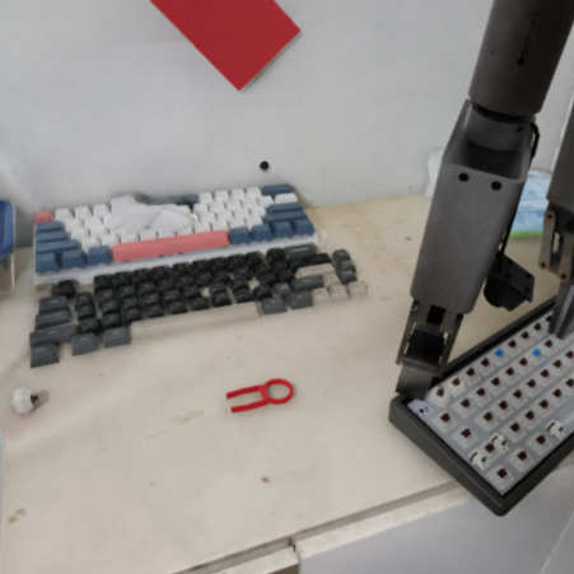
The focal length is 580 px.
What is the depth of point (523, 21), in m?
0.27
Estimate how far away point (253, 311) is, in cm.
55.1
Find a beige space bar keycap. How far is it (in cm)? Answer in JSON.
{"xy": [149, 325], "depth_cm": 52.6}
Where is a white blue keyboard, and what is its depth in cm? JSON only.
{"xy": [248, 220], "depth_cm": 64.3}
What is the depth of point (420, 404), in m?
0.46
